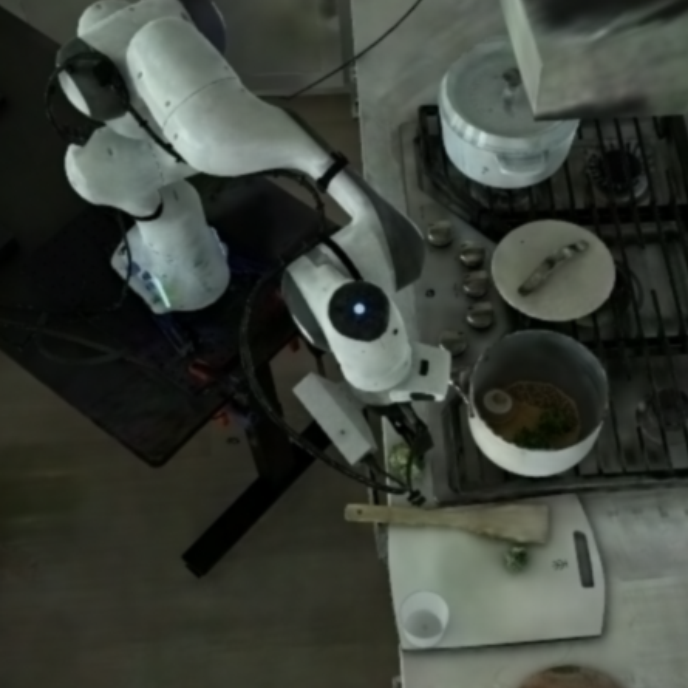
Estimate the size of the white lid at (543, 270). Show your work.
True size ≈ 20.2 cm
Edges: (492, 270), (615, 270)
Apparent size = 615 - 492 = 123 px
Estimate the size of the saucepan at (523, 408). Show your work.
True size ≈ 21.0 cm
Edges: (473, 434), (602, 369)
Apparent size = √((602 - 473)² + (434 - 369)²) = 144 px
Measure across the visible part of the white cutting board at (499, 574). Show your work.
True size ≈ 31.0 cm
Edges: (389, 586), (601, 563)
Apparent size = √((601 - 389)² + (586 - 563)²) = 213 px
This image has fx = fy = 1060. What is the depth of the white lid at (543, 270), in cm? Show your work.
Depth = focal length · true size / apparent size = 1060 · 20.2 / 123 = 174.1 cm
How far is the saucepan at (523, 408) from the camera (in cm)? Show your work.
Depth = focal length · true size / apparent size = 1060 · 21.0 / 144 = 154.6 cm
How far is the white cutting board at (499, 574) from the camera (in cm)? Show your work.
Depth = focal length · true size / apparent size = 1060 · 31.0 / 213 = 154.3 cm
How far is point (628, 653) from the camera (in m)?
1.500
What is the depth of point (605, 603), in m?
1.523
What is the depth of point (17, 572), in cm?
251.3
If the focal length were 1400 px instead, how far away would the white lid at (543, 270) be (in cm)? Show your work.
Depth = focal length · true size / apparent size = 1400 · 20.2 / 123 = 229.9 cm
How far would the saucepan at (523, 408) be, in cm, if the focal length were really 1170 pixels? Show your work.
Depth = focal length · true size / apparent size = 1170 · 21.0 / 144 = 170.6 cm
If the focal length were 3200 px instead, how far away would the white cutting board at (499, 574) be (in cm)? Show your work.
Depth = focal length · true size / apparent size = 3200 · 31.0 / 213 = 465.7 cm
